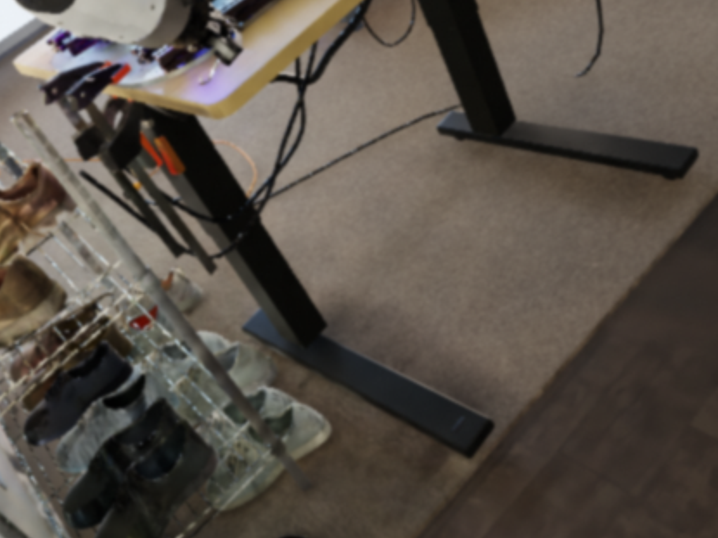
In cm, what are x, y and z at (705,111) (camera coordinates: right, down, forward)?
(79.9, -36.4, 187.5)

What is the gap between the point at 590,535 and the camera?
1.297m

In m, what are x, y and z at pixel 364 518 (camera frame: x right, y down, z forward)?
(0.009, 0.438, 1.476)

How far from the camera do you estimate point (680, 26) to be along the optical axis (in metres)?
2.157

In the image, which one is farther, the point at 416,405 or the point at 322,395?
the point at 322,395

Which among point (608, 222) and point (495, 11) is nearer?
point (608, 222)

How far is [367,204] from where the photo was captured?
2.155 meters

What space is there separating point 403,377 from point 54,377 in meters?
0.772

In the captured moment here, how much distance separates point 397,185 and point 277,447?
90.1 cm

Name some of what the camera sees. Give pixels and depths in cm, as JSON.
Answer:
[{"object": "wire shoe rack", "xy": [147, 281], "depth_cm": 121.8}, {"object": "brown shoe", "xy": [12, 312], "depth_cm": 120.8}, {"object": "dark shoe", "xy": [120, 530], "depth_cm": 139.4}]

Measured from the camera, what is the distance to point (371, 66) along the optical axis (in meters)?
2.726

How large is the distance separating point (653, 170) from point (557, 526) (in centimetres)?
80.8

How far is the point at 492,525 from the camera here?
1376mm

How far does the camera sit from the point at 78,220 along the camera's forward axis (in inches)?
109.58

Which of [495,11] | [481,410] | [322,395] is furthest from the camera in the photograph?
[495,11]

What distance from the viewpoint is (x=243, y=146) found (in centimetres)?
268.6

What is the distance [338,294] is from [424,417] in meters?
0.503

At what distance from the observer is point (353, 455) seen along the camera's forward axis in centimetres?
158.3
